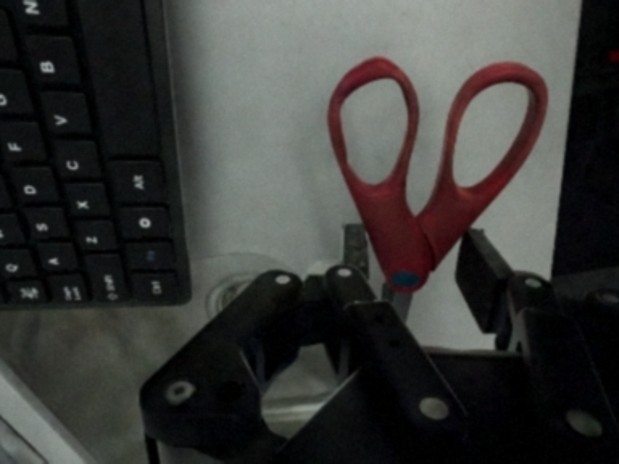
What's the distance from my viewpoint to point <199, 427>, in cm? Leave out the unit.

7.8

In this photo, does the red scissors at <405, 244> lie less than 10 cm from the point the shot was taken from? Answer yes or no.

No

So how far away from us is point <149, 137> in this picture, in cm? Leave out the unit.

16.3

How far into the scene is point <223, 23>, counting from the camera, in cm? Leave out the unit.

18.9

